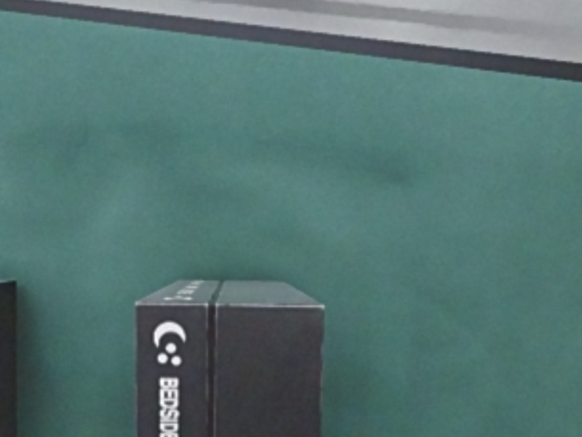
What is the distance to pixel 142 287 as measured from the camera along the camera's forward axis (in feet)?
0.607

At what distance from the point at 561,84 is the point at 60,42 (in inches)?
9.86

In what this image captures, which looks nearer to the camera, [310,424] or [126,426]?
[310,424]

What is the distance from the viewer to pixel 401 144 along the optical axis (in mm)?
212

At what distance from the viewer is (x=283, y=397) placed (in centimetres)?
10.4

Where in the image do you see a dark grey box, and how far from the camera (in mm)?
[249,355], 104 mm

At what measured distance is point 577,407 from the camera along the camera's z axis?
213mm

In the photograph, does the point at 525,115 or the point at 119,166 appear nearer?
the point at 119,166

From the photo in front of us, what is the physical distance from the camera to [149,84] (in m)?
0.195

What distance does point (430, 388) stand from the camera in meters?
0.203

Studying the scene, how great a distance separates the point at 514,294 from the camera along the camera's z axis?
21.4 centimetres

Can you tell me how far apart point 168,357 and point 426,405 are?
15.5cm

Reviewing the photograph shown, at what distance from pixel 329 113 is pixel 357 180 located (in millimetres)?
36

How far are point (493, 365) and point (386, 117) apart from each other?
0.138 metres

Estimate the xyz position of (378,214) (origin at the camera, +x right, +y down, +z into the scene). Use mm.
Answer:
(41, 0, 207)

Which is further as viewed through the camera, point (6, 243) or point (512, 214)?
point (512, 214)

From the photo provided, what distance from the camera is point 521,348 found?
0.212 m

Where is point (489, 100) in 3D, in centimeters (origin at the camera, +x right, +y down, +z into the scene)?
(9.6, -5.6, 22.1)
